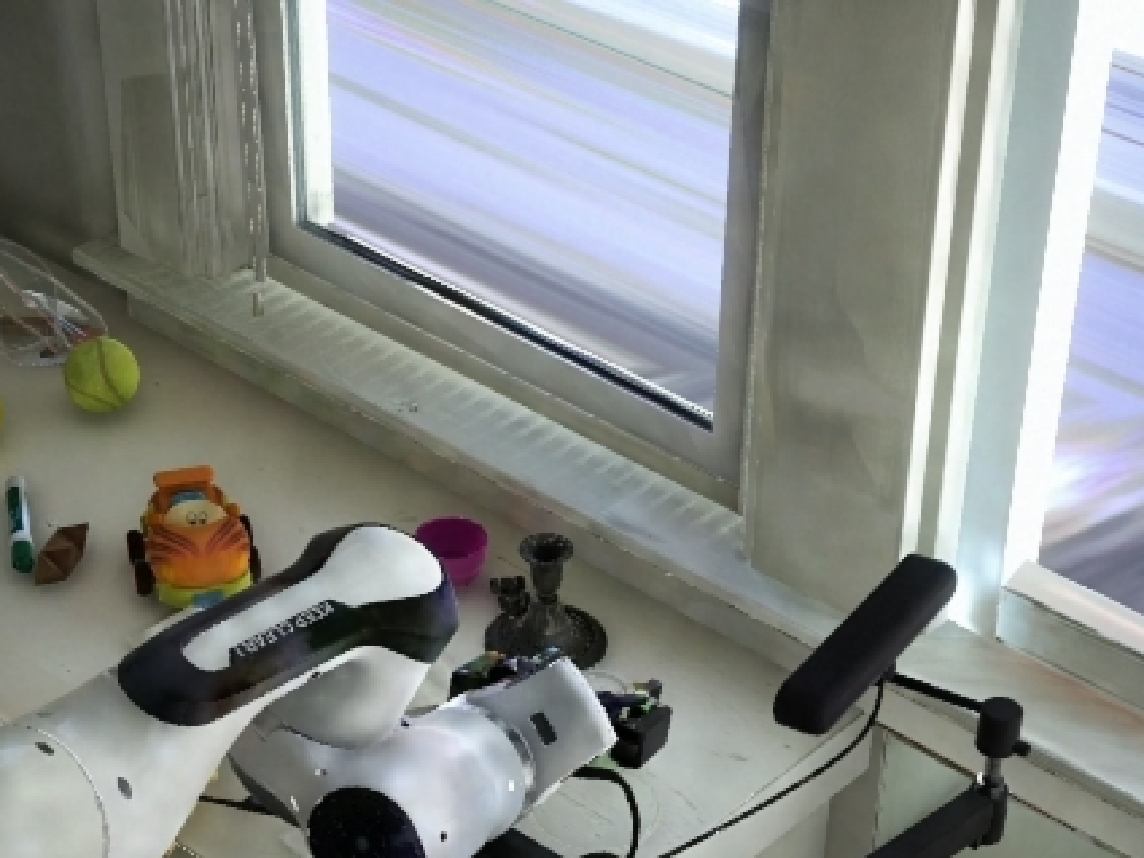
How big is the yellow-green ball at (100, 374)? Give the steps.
Actual size ≈ 6.1 cm
Edges: (75, 400), (126, 349)
Size in the image = √((126 − 75)² + (400 − 349)²) = 72 px
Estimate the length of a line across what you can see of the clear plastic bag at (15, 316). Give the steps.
Actual size ≈ 9.1 cm
Edges: (1, 355), (38, 258)
Size in the image = √((38 − 1)² + (355 − 258)²) = 104 px
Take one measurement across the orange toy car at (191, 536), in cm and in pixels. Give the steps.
Actual size ≈ 9.8 cm
Edges: (127, 552), (249, 523)
Size in the image = √((249 − 127)² + (552 − 523)²) = 125 px
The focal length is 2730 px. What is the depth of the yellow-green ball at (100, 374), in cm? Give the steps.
Distance from the camera = focal length × actual size ÷ size in the image = 2730 × 6.1 ÷ 72 = 231.3 cm
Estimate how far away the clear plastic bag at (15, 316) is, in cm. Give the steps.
Distance from the camera = focal length × actual size ÷ size in the image = 2730 × 9.1 ÷ 104 = 238.9 cm
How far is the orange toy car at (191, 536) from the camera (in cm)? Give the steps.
Distance from the camera = focal length × actual size ÷ size in the image = 2730 × 9.8 ÷ 125 = 214.0 cm
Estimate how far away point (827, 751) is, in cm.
200.3
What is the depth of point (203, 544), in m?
2.087
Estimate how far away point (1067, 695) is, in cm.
192.2
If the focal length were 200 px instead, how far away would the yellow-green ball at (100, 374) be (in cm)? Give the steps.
Distance from the camera = focal length × actual size ÷ size in the image = 200 × 6.1 ÷ 72 = 16.9 cm
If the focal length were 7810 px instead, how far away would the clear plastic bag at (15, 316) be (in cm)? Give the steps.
Distance from the camera = focal length × actual size ÷ size in the image = 7810 × 9.1 ÷ 104 = 683.4 cm
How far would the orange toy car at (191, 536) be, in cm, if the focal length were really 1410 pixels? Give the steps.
Distance from the camera = focal length × actual size ÷ size in the image = 1410 × 9.8 ÷ 125 = 110.5 cm
